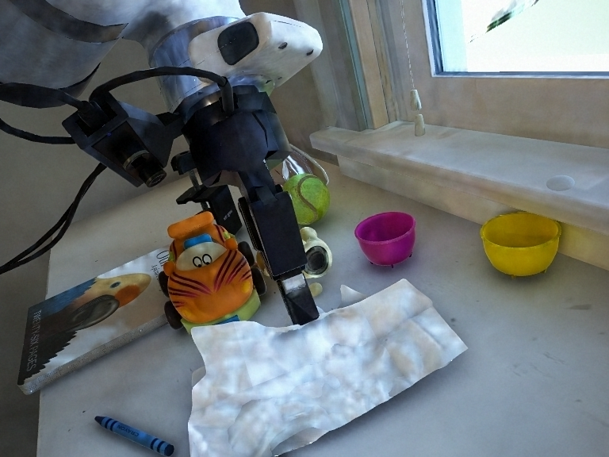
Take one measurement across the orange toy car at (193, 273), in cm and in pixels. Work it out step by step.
Physical size ≈ 9.9 cm
Edges: (159, 283), (254, 258)
Size in the image = √((254 − 159)² + (283 − 258)²) = 98 px
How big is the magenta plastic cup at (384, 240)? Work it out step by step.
Physical size ≈ 5.5 cm
Edges: (357, 240), (415, 240)
Size in the image = 415 − 357 = 58 px
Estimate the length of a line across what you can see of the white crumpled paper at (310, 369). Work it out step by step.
Physical size ≈ 18.7 cm
Edges: (192, 403), (451, 330)
Size in the image = √((451 − 192)² + (403 − 330)²) = 269 px
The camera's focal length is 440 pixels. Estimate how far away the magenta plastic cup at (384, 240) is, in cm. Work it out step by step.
Depth = focal length × physical size / size in the image = 440 × 5.5 / 58 = 41.7 cm
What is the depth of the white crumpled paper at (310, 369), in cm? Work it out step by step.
Depth = focal length × physical size / size in the image = 440 × 18.7 / 269 = 30.6 cm
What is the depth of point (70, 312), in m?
0.49
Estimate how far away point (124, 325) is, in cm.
43.5
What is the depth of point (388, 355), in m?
0.31
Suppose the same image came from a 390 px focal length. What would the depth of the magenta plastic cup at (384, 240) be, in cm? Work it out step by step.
Depth = focal length × physical size / size in the image = 390 × 5.5 / 58 = 37.0 cm
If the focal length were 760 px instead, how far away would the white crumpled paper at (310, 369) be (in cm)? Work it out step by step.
Depth = focal length × physical size / size in the image = 760 × 18.7 / 269 = 52.8 cm
